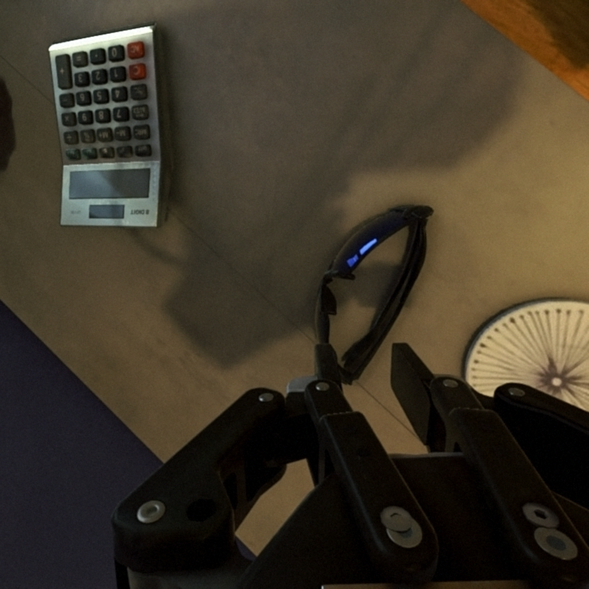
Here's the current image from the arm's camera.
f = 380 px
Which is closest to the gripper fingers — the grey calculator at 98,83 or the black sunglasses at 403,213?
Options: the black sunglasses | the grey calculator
the black sunglasses
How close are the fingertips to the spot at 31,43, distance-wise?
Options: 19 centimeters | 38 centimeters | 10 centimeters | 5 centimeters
38 centimeters
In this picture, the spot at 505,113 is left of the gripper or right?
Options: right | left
right
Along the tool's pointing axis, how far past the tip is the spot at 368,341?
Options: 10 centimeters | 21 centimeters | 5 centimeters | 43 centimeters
10 centimeters
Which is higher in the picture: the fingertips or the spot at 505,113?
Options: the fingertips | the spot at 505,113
the spot at 505,113
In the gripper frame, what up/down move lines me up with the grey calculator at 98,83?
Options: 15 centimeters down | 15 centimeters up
15 centimeters up
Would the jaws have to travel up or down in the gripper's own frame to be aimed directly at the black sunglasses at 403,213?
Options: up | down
up
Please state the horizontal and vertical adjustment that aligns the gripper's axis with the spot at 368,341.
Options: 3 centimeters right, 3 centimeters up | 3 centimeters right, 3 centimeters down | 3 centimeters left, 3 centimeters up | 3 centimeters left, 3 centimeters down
3 centimeters right, 3 centimeters down
